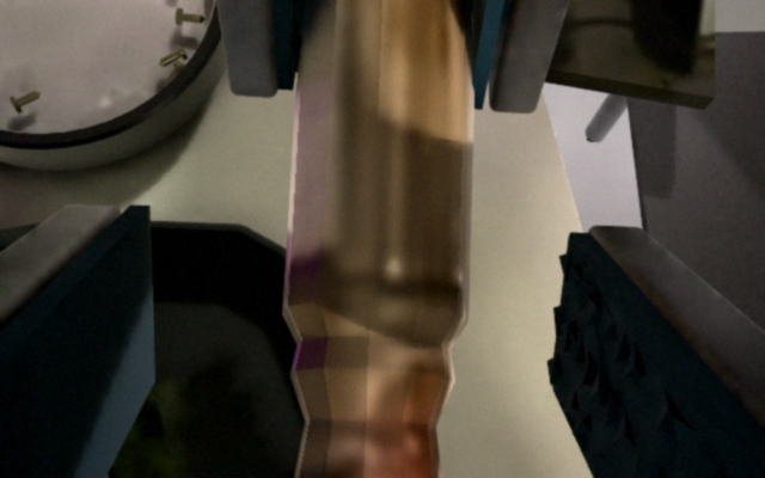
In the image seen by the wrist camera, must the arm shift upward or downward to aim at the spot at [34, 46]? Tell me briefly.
Go up.
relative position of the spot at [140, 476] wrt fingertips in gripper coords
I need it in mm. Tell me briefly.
44 mm left, 61 mm down and 66 mm forward to get there.
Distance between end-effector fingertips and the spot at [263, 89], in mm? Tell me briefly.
That's about 33 mm.
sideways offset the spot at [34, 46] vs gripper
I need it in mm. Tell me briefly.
78 mm left, more or less.
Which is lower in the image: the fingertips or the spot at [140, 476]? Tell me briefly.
In the image, the spot at [140, 476] appears lower than the fingertips.
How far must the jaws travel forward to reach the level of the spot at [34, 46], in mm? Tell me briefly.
129 mm forward.
